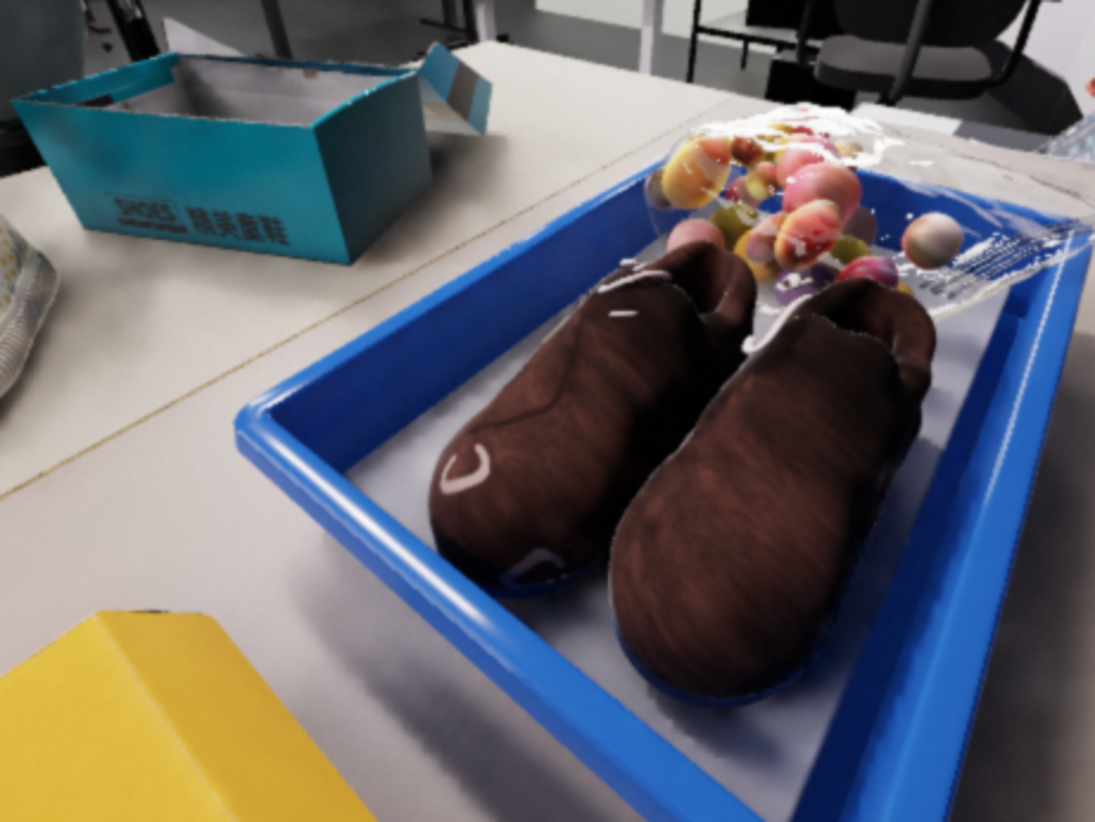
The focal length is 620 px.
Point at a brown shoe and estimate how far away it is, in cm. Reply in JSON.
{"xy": [782, 450], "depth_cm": 19.6}
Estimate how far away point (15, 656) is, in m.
0.226
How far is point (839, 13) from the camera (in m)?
1.716
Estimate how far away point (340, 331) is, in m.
0.375
